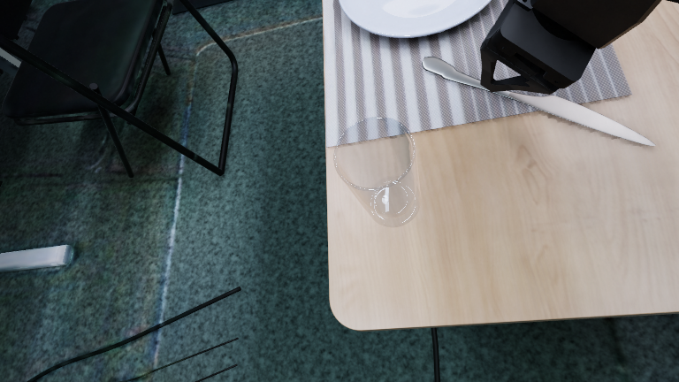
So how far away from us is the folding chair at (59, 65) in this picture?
About 1189 millimeters.

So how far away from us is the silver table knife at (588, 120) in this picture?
About 380 millimeters.

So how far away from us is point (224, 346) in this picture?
About 1143 millimeters.

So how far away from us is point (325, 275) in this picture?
About 1144 millimeters.

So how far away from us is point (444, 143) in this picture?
About 413 millimeters.

